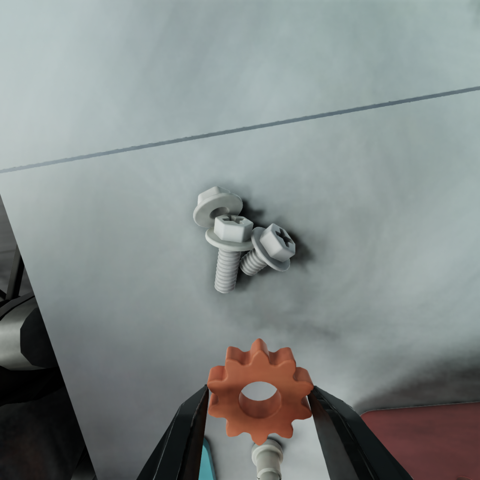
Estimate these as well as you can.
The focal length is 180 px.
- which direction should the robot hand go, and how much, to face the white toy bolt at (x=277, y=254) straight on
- Right: 1.2 cm, then up: 7.1 cm
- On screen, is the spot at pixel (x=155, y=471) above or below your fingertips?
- Below
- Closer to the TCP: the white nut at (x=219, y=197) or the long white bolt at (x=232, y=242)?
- The long white bolt
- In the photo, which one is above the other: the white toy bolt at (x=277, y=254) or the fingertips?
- The white toy bolt at (x=277, y=254)
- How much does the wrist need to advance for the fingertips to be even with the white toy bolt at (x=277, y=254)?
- 1.2 cm
